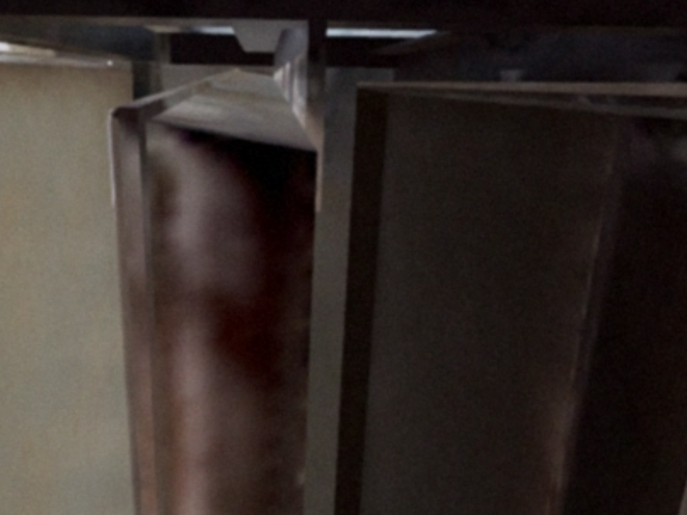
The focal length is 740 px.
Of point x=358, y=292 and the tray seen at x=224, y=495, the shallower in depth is the tray seen at x=224, y=495.
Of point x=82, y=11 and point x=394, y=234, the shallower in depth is point x=82, y=11.
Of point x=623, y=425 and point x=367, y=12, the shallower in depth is point x=367, y=12.
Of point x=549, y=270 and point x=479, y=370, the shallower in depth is point x=549, y=270.
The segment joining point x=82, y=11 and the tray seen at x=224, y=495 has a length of 8.2 cm.
